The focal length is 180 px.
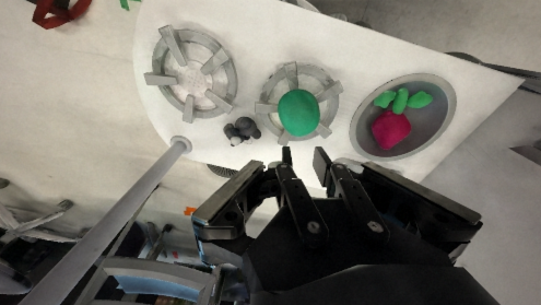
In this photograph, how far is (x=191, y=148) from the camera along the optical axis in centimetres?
36.4

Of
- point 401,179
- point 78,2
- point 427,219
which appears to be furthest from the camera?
point 78,2

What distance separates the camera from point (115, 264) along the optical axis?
30.37 inches

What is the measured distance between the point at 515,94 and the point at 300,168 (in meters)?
0.352

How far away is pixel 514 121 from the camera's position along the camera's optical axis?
0.262 metres

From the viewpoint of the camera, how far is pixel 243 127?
29.0 cm

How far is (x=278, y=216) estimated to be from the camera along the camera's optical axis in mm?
89

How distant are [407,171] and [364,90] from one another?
8.34 inches

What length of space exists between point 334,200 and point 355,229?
0.071 ft

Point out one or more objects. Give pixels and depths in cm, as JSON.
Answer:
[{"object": "magenta radish plushy", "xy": [387, 138], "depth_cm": 33.1}, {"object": "green plushy", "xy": [296, 116], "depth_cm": 23.7}, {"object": "gray plushy", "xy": [240, 127], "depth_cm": 30.0}]

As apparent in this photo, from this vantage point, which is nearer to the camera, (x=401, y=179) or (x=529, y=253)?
(x=401, y=179)

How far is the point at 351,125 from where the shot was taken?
31.4 cm

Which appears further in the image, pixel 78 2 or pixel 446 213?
pixel 78 2

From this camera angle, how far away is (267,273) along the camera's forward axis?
6.2 centimetres

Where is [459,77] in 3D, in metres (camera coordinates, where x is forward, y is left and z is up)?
(0.263, -0.282, 0.112)

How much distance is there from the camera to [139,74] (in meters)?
0.291

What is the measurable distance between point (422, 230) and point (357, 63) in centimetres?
25.0

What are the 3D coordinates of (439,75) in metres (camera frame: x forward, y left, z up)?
(0.264, -0.253, 0.114)
